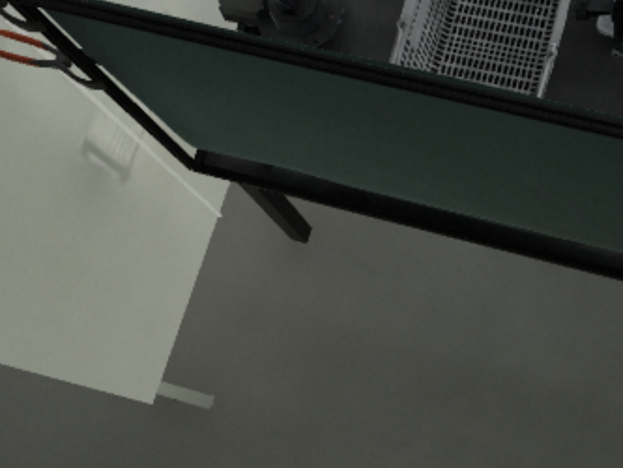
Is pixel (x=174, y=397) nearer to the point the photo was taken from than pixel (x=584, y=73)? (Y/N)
N.
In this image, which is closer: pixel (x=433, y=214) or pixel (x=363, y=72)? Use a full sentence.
Between pixel (x=363, y=72) and pixel (x=433, y=214), the nearer to the camera turns out to be pixel (x=363, y=72).
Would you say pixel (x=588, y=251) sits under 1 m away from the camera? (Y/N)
N.
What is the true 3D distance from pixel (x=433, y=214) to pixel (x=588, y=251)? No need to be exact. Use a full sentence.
Measured in 3D, the distance from pixel (x=433, y=214) to pixel (x=588, y=251) is 0.4 m.
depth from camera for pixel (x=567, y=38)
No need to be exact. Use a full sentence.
Along the camera's viewing axis, pixel (x=567, y=38) is 2.3 m out.
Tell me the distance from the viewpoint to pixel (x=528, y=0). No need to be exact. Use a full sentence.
The distance from the camera to pixel (x=528, y=0) is 2.4 m.
